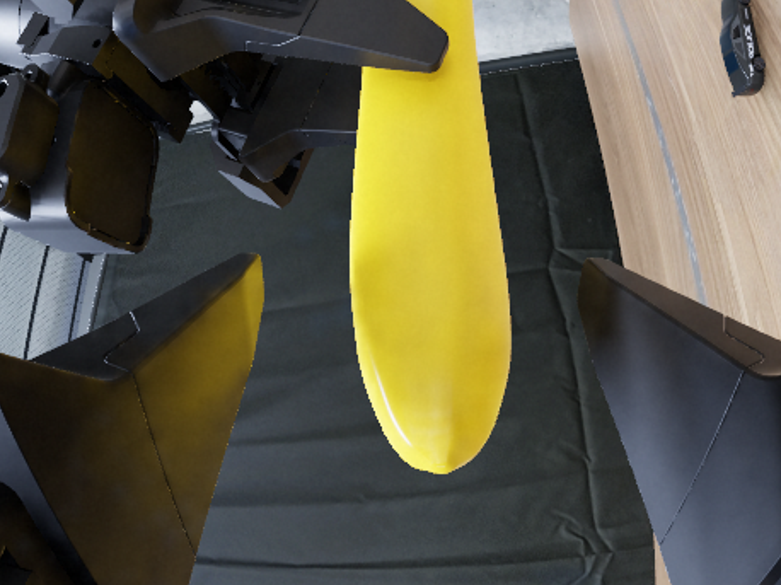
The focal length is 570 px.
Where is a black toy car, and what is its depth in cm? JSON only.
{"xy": [746, 70], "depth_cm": 30.2}
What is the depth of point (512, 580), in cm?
59.1
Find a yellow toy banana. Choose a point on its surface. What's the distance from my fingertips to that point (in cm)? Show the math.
Where the fingertips would meet: at (423, 282), depth ~ 11.2 cm
Yellow toy banana: at (415, 323), depth ~ 9.5 cm
Ahead = object depth - fingertip depth = 9.5 - 11.2 = -1.7 cm
Right of the fingertips ~ -0.2 cm
Down from the fingertips ~ 0.5 cm
Total distance = sqrt(ahead**2 + right**2 + down**2) = sqrt((-1.7)**2 + (-0.2)**2 + 0.5**2) = 1.8 cm
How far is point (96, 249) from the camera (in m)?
0.171
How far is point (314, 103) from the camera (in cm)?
19.1
